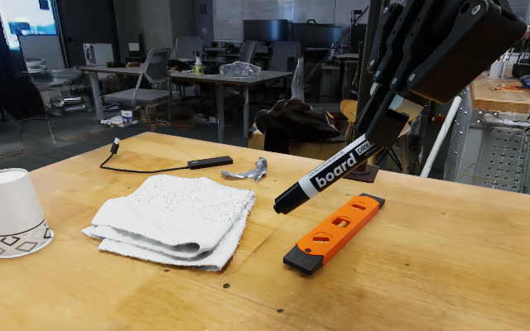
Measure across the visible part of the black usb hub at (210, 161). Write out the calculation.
Physical span ≈ 9.3 cm
Opposite edges: (188, 165), (232, 159)
Span in the image = sqrt((232 - 188)^2 + (165 - 159)^2) = 44 px
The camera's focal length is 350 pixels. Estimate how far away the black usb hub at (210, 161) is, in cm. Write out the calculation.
Distance from the camera = focal length * physical span / span in the image = 350 * 9.3 / 44 = 74.0 cm
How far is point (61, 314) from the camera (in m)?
0.35
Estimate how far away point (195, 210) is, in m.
0.53
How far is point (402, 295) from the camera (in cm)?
38.1
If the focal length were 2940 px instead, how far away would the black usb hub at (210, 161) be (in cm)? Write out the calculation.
Distance from the camera = focal length * physical span / span in the image = 2940 * 9.3 / 44 = 621.4 cm
